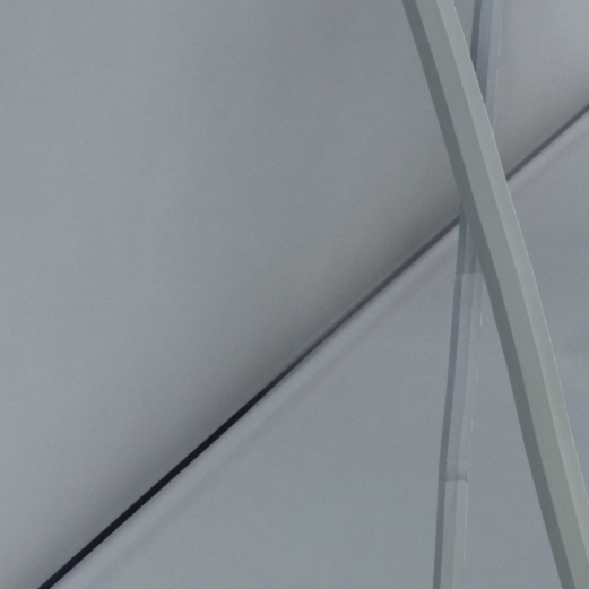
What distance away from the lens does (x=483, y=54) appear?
0.43 metres

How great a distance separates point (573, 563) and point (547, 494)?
0.48 inches

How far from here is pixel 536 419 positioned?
0.40 meters

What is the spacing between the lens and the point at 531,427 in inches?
15.71

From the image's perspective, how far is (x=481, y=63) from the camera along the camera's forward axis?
1.403 feet

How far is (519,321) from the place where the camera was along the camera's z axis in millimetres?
398

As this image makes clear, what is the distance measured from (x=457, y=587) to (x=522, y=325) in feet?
0.18

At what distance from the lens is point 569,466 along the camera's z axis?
39.9 cm

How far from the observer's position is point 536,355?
39.8 centimetres

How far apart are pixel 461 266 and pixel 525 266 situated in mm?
30

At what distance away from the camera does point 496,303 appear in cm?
39.9

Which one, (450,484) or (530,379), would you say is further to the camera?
(450,484)

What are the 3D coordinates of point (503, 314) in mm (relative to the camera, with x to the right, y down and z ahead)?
(34, 3, 399)

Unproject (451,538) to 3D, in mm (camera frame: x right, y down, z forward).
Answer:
(28, 43, 424)

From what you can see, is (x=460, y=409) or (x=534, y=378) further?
(x=460, y=409)

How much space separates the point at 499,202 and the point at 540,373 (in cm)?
2.9
